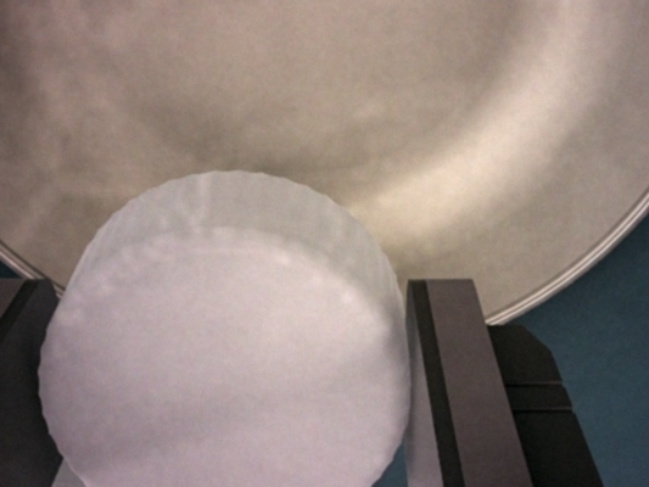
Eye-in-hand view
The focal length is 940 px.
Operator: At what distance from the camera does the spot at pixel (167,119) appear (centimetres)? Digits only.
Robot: 15
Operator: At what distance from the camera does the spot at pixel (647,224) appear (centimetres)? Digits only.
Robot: 16
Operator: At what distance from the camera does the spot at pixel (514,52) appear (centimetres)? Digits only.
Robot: 15
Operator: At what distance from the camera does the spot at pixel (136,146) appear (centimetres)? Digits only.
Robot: 16
